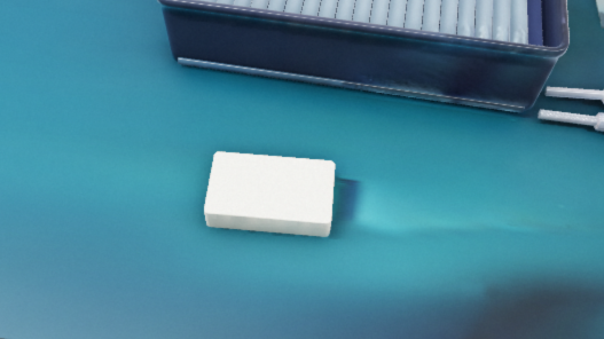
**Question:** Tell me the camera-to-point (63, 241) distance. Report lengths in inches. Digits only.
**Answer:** 15.7

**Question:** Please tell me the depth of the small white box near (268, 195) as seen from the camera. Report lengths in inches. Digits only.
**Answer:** 15.7

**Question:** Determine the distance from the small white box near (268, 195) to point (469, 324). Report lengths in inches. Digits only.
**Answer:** 5.4

